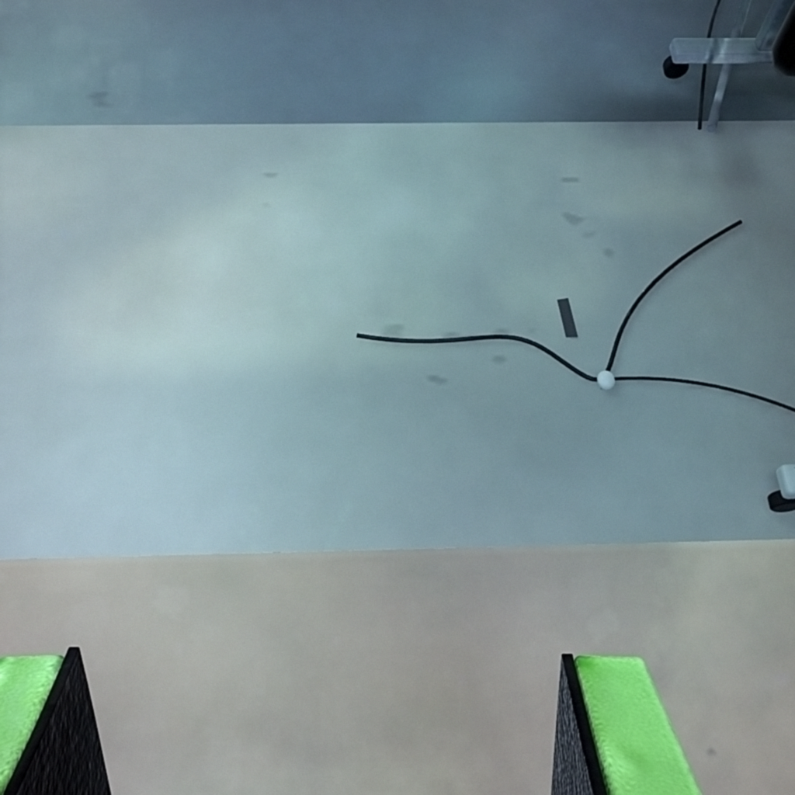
### Find the offset of the point at (520, 755) from the fingertip point, expressed in the gripper frame. Answer in cm. Just the number. Use signs: + is left and down and forward.
-6.2, 22.2, 22.0

### Does the point at (498, 613) lie on the left-hand or right-hand side of the gripper?
right

### Where does the point at (744, 741) lie vertically with respect to the gripper's line of approach, according to the wrist camera (cm)? Just the number. Use signs: + is down.
22.0

### Compared with the jaws, is the point at (744, 741) on the left or the right?
right

### What is the forward (approach-axis) distance from the jaw tips to the point at (498, 613) (cm)? Just the number.
26.7

### Tell me how far into the scene the point at (744, 741) sits, measured from the camera. Answer in cm. Just the number.
38.3

